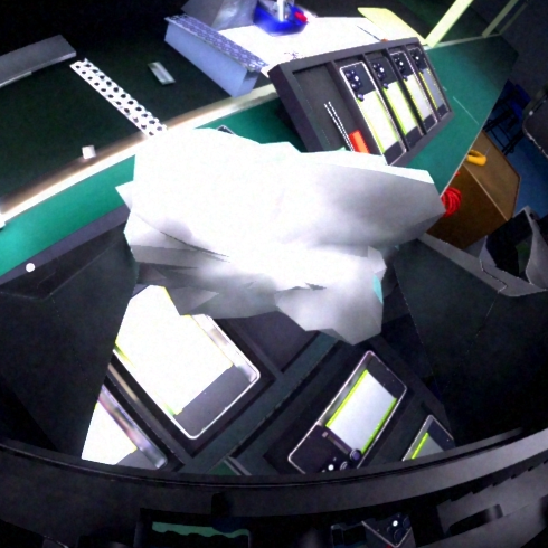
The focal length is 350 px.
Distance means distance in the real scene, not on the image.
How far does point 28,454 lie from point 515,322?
9.4 cm

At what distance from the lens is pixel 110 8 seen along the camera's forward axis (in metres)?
0.420

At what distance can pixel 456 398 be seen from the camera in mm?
82

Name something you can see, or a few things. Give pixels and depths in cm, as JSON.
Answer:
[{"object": "dark grey tray", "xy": [310, 114], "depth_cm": 38.2}, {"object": "white crumpled tissue", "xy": [185, 232], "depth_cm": 8.7}, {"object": "phone", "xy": [347, 428], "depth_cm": 36.1}]

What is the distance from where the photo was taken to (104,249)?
80 millimetres

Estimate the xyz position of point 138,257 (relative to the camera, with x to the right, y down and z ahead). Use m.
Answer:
(-0.037, -0.004, 0.091)

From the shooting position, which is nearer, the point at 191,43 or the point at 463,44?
the point at 191,43

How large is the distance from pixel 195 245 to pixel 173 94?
40.2 centimetres

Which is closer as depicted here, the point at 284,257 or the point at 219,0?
the point at 284,257

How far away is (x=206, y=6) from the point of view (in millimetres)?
453

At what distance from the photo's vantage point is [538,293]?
56mm

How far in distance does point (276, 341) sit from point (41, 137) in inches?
13.01

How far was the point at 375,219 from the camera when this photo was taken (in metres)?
0.088

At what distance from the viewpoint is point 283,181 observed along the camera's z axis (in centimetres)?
8.3

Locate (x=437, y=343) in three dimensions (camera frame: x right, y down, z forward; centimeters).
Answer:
(4.6, 2.1, 9.1)

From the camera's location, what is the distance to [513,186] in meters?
0.980

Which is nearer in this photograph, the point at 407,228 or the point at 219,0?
the point at 407,228

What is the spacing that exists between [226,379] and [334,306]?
0.592 feet
